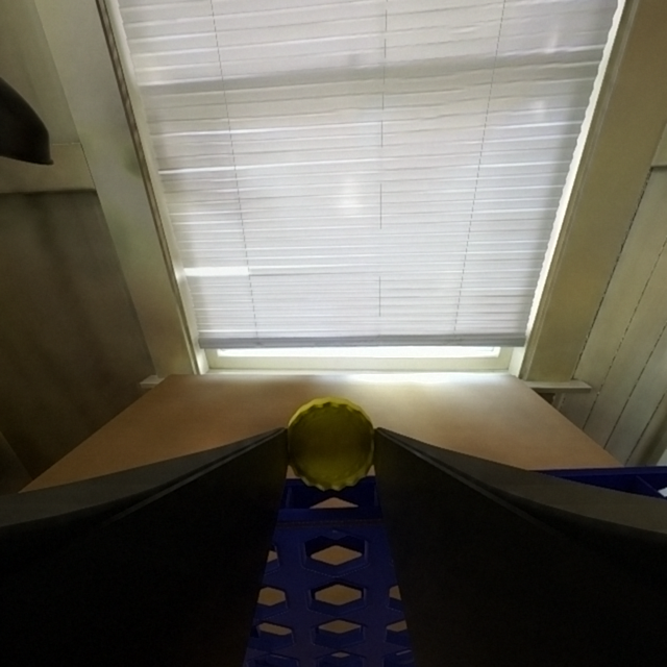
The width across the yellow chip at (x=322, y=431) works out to 1 inch.
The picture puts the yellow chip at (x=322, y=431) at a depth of 3 inches.
